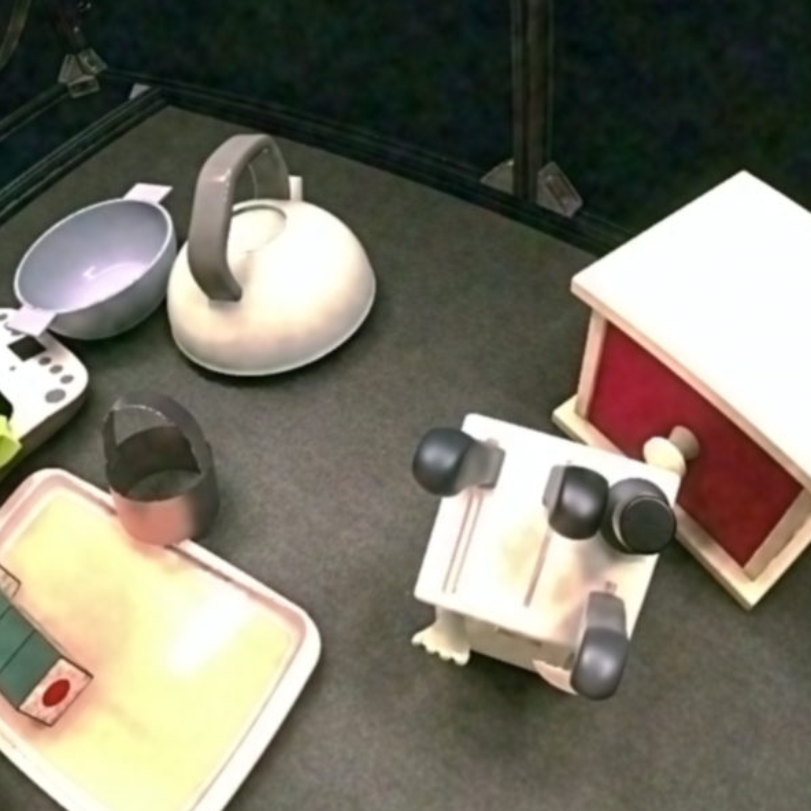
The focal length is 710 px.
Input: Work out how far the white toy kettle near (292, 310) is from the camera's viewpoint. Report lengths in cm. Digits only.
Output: 39.6
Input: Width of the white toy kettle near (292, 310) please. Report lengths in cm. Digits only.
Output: 12.2
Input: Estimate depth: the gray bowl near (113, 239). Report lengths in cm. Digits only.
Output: 51.2
